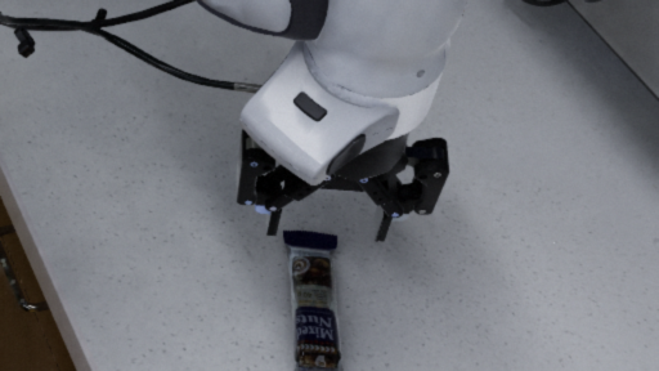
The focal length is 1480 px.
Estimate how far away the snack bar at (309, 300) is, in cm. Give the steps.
Actual span ~ 3.5 cm
Endpoints: (291, 301), (335, 299)
Apparent span = sqrt((335 - 291)**2 + (301 - 299)**2) = 44 px
Distance from the camera = focal length * actual span / apparent span = 1480 * 3.5 / 44 = 117.7 cm
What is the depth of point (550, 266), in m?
1.252
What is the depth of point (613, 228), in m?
1.298
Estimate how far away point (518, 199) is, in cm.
131.0
